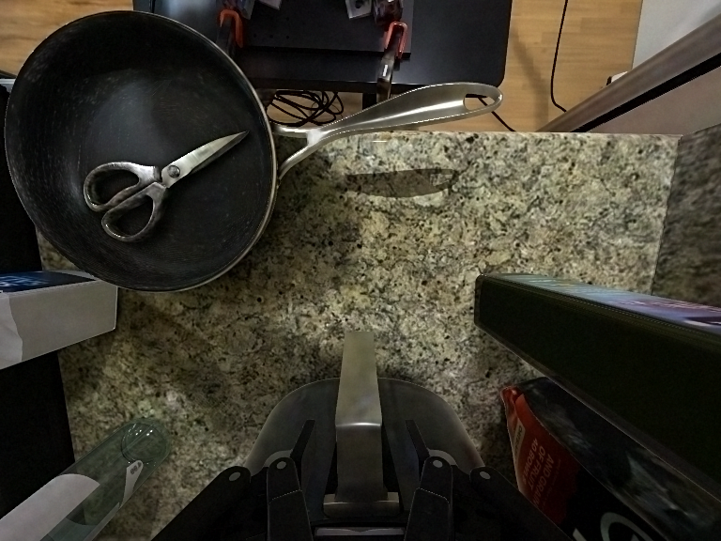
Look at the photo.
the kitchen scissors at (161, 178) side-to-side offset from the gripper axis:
0.24 m left
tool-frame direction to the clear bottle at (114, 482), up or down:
down
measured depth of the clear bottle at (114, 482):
0.24 m
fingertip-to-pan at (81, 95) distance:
0.45 m
